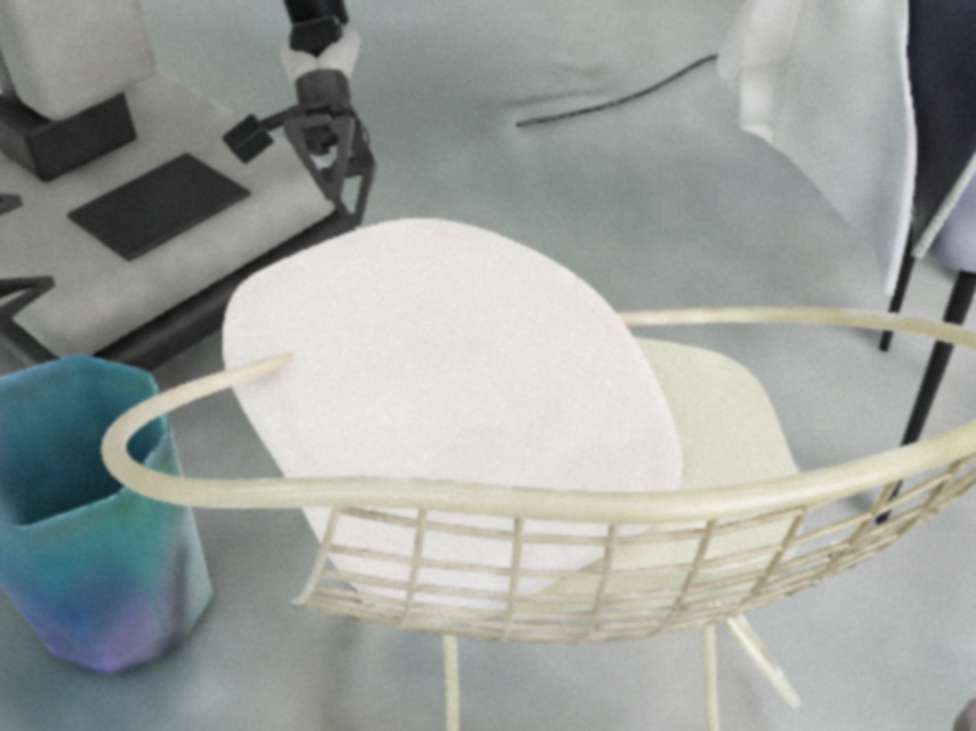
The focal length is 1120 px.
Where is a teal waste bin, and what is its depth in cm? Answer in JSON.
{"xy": [45, 535], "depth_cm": 104.6}
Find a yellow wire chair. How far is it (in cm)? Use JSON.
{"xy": [727, 505], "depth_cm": 43.2}
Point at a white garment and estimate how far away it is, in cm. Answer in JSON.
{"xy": [862, 160], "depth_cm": 103.4}
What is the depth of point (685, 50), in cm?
218.6
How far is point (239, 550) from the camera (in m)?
1.36
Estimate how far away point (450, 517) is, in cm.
75.8
